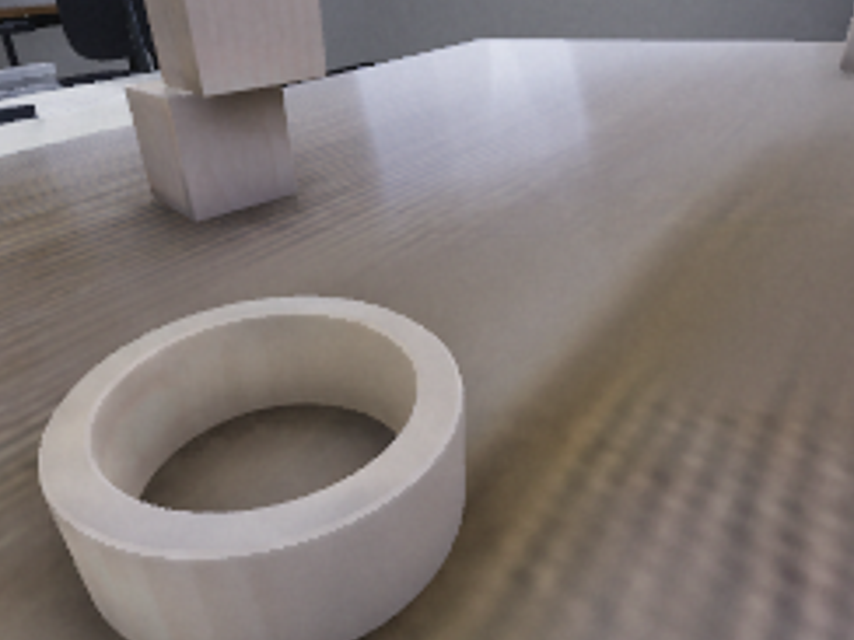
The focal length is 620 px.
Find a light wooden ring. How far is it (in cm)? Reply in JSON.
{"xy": [190, 582], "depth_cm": 4.7}
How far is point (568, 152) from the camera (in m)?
0.186
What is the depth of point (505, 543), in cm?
6.3
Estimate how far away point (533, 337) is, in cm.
9.7
